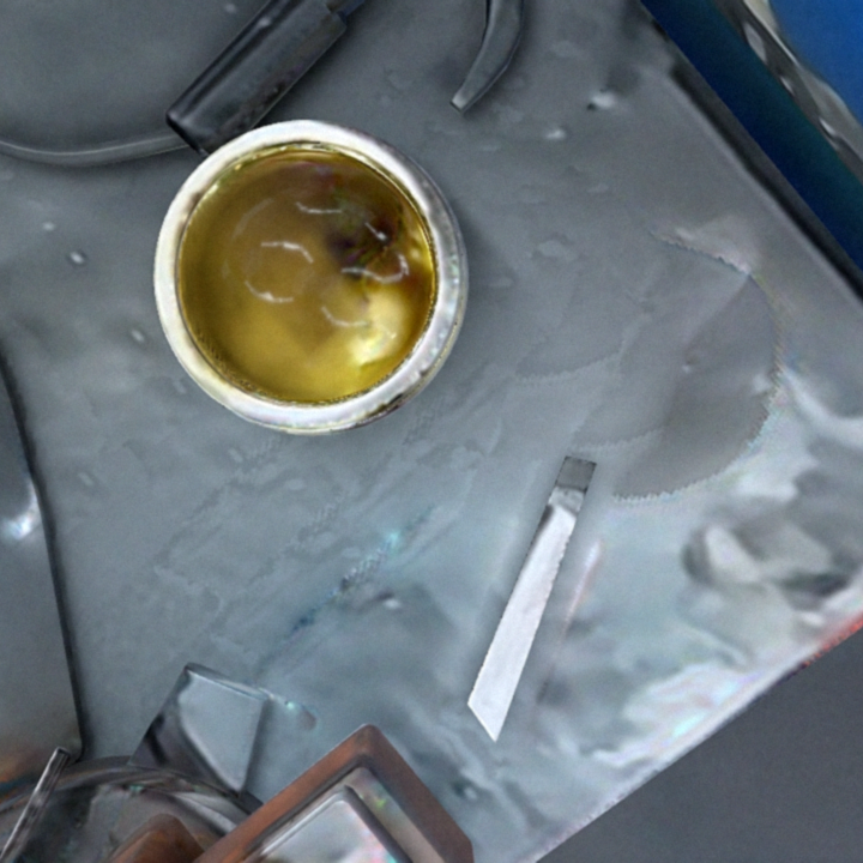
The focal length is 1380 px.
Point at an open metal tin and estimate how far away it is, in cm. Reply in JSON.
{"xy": [263, 282], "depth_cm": 50.4}
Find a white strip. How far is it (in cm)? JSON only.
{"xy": [487, 692], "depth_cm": 53.5}
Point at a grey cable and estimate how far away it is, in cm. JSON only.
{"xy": [47, 155], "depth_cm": 52.3}
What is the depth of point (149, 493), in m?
0.540
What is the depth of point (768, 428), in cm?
53.0
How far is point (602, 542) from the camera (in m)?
0.534
